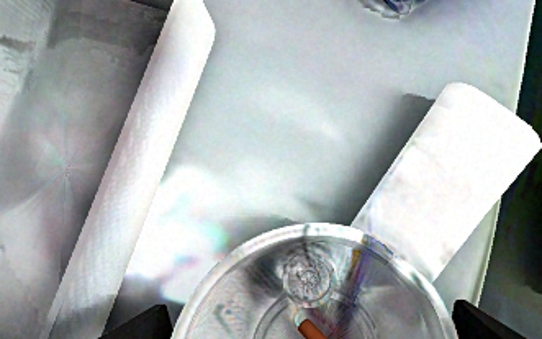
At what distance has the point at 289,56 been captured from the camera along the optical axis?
0.448 ft

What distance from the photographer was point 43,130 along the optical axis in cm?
14.0

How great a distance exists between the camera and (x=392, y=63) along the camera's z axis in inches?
5.11

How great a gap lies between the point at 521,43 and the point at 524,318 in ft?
0.388

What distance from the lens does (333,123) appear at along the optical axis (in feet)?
0.417

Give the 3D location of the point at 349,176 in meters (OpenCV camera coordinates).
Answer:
(0.030, 0.003, 0.121)

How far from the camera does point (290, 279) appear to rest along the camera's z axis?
0.343 feet

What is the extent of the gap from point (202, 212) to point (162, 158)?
0.023 meters

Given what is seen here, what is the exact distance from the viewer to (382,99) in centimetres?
12.7

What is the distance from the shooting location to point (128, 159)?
0.110 metres

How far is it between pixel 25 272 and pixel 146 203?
0.153 ft

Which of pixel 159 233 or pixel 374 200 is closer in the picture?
pixel 374 200

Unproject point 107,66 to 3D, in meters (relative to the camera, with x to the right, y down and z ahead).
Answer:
(-0.060, -0.038, 0.143)

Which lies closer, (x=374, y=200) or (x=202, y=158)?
(x=374, y=200)

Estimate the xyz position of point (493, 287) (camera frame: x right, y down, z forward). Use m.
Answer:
(0.101, 0.053, 0.132)

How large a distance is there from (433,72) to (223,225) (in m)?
0.100

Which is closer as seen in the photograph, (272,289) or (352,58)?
(272,289)

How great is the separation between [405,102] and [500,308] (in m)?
0.102

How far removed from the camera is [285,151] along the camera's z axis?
5.01 inches

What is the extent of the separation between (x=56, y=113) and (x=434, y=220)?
0.140 meters

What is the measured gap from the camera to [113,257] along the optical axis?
0.115m
